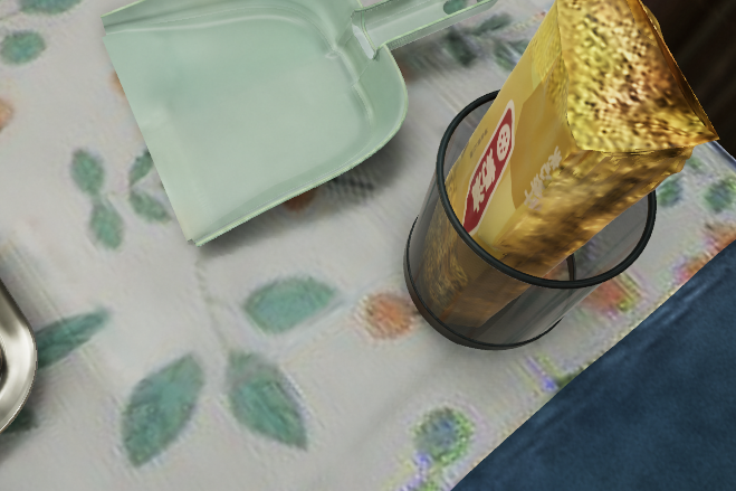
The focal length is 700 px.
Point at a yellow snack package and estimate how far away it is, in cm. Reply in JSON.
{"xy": [551, 124], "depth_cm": 19.5}
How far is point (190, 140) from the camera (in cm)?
34.0
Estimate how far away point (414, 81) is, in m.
0.385
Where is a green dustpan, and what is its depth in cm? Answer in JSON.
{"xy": [282, 97], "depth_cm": 36.2}
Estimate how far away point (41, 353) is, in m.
0.288
